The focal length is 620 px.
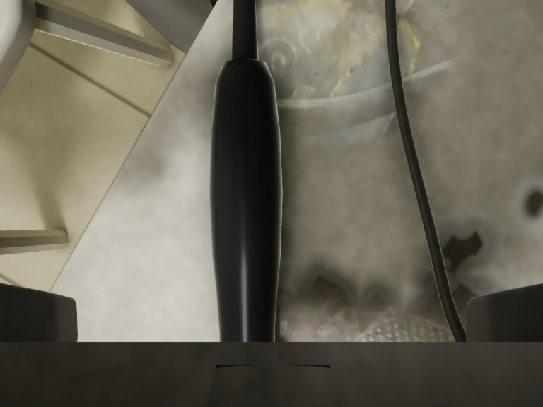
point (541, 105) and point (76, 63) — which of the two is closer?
point (541, 105)

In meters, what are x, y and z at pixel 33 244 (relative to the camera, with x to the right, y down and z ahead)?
(-0.315, 0.055, 0.824)

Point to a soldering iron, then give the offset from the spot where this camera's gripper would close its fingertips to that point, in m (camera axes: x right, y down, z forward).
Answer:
(242, 181), offset (-0.009, -0.032, 0.053)

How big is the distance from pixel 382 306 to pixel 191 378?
191mm

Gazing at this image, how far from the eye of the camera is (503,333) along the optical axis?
0.118m

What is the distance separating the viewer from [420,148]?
0.213 meters

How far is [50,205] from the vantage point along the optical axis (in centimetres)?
94.7

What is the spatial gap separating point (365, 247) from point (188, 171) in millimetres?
67

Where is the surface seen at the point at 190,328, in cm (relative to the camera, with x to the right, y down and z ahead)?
(-2.9, 4.4, 22.0)

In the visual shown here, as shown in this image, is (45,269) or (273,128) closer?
(273,128)

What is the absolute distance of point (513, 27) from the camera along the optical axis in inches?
8.24

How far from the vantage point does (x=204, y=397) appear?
0.032 metres

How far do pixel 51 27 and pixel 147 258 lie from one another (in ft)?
1.398

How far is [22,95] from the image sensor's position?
932 millimetres

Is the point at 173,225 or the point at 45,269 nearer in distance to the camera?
the point at 173,225

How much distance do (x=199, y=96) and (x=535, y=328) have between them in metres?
0.139

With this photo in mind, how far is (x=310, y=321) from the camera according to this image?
0.720 feet

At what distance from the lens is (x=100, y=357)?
38 millimetres
